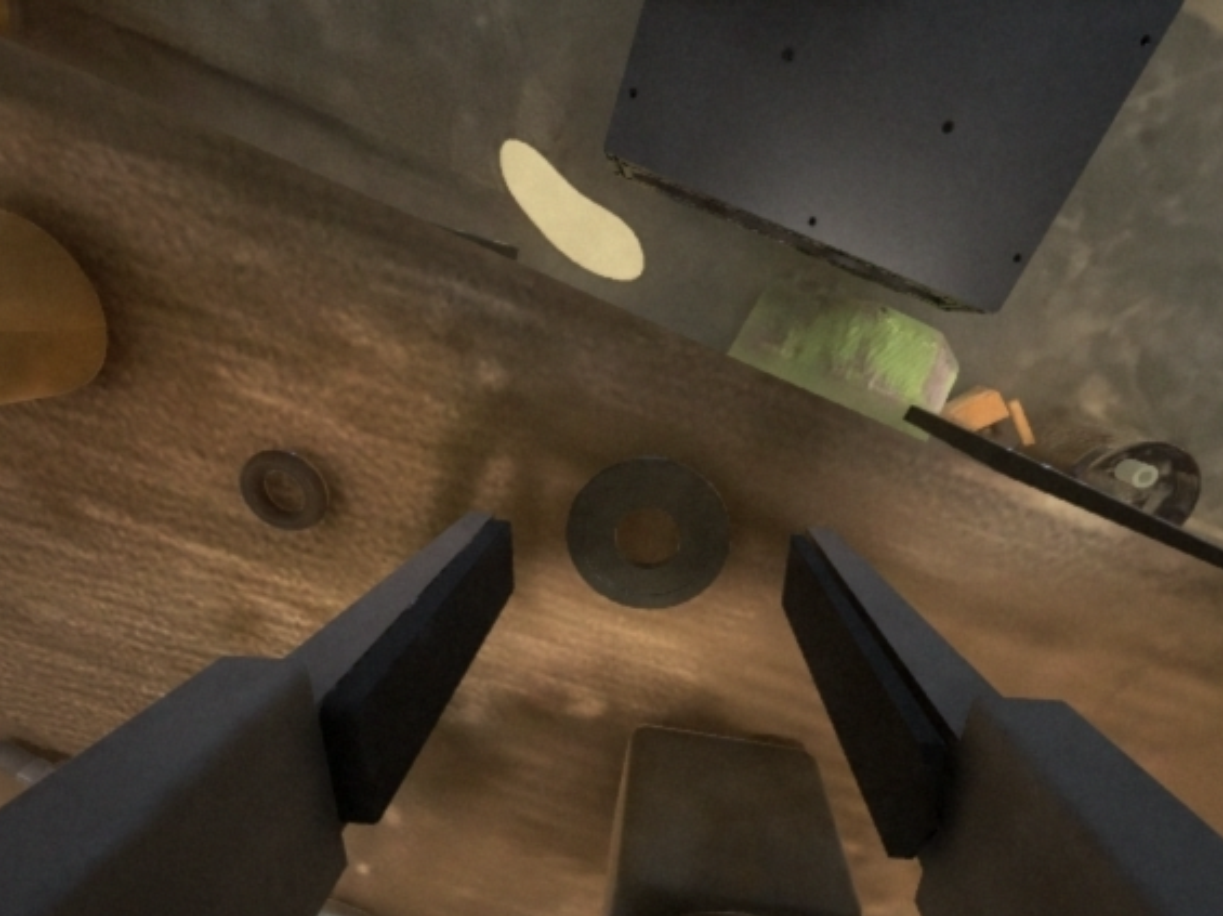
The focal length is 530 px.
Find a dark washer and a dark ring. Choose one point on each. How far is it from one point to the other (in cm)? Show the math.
Dark washer: at (648, 581), depth ≈ 9.3 cm
Dark ring: at (306, 514), depth ≈ 9.0 cm
Offset across the image ≈ 5.9 cm
Depth offset = 9.3 - 9.0 = 0.3 cm
Straight-line distance = sqrt(offset across the image^2 + depth offset^2) = sqrt(5.9^2 + 0.3^2) = 5.9 cm
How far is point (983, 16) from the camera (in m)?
0.535
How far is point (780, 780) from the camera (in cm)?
9.8
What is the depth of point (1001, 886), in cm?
3.5
